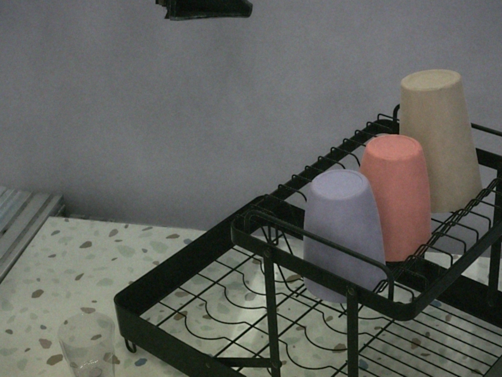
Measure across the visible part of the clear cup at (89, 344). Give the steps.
True span ≈ 6.1 cm
Opposite edges: (59, 344), (115, 344)
Span in pixels = 115 - 59 = 56 px
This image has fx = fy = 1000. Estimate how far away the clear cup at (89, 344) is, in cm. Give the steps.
Distance = focal length * true span / span in pixels = 1000 * 6.1 / 56 = 108.9 cm
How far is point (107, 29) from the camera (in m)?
1.329
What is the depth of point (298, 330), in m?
1.207
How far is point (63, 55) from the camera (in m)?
1.368
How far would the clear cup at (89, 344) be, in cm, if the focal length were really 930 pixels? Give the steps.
Distance = focal length * true span / span in pixels = 930 * 6.1 / 56 = 101.3 cm
